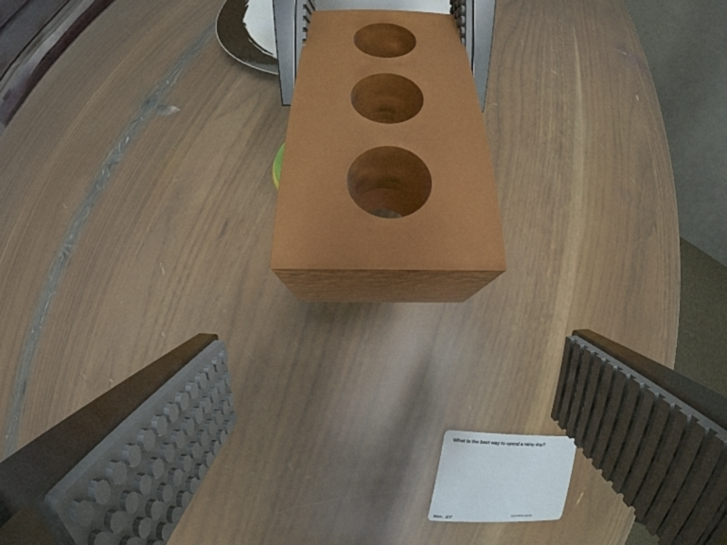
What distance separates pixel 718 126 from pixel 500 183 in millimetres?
1155

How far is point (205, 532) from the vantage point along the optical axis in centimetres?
15.7

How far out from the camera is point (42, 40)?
0.254 metres

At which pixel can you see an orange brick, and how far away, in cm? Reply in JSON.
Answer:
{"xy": [415, 85], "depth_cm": 9.1}

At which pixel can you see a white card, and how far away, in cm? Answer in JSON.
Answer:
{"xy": [466, 475], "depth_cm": 16.8}

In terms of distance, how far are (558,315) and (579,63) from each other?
0.871 ft

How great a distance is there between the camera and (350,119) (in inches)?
3.40

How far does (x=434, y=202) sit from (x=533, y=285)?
152 mm

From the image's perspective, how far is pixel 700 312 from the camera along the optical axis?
3.457 feet

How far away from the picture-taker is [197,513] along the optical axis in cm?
16.1

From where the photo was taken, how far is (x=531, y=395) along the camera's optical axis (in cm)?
18.2

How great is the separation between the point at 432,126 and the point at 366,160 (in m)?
0.019

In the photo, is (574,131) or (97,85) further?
(97,85)

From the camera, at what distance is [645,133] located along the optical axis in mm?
243

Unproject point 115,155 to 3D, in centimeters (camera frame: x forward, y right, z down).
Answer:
(23.4, -20.7, -9.7)

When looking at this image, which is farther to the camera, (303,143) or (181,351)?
(303,143)

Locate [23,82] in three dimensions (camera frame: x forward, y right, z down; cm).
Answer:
(26.2, -44.9, -25.1)

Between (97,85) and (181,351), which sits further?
(97,85)

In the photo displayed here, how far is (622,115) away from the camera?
248mm
